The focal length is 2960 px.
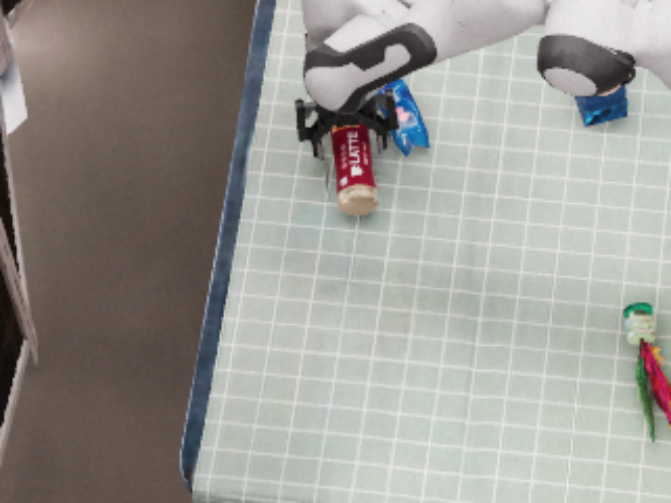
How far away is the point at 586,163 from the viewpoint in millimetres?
4157

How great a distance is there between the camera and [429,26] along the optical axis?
370.1cm

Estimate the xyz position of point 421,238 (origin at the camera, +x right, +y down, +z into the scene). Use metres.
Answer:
(0.119, -0.017, 4.113)

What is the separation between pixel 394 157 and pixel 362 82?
0.382m

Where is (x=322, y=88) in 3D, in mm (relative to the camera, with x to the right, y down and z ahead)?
(-16, -212, 3847)

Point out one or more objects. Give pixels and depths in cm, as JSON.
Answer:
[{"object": "red coffee bottle", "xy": [354, 182], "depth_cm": 409.4}, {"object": "colourful toy", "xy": [642, 316], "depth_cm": 399.9}]

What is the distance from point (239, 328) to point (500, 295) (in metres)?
0.362

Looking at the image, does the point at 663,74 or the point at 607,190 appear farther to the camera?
the point at 607,190

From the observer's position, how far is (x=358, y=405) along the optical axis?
3.998m

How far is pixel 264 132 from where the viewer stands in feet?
13.796

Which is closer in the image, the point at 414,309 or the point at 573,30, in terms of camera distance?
the point at 573,30

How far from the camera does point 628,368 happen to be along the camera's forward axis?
13.143 ft

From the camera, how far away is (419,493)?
3.934 meters

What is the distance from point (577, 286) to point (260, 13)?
2.092 feet

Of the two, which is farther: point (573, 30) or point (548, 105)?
point (548, 105)

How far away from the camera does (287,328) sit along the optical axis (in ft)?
13.313

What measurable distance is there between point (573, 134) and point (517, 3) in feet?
2.005

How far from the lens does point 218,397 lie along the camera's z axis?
4014 mm
